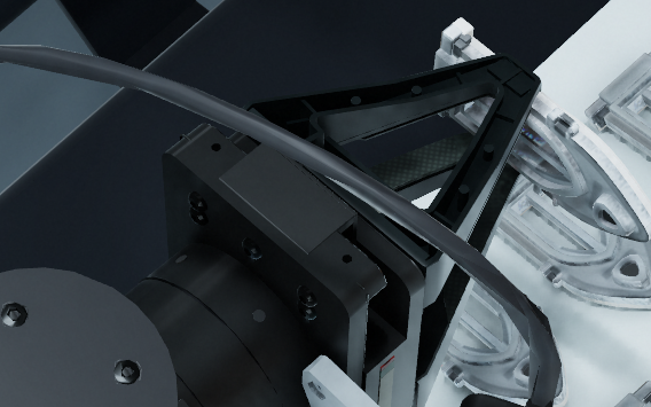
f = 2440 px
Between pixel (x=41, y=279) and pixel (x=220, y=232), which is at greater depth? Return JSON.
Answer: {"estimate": "pixel (x=220, y=232)"}
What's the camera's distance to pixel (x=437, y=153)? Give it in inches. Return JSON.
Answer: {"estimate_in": 26.6}
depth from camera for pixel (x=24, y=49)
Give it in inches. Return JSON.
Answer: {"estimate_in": 21.9}
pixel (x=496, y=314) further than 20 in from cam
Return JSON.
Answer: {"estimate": true}
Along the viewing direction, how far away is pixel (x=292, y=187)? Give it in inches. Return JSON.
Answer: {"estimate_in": 23.3}
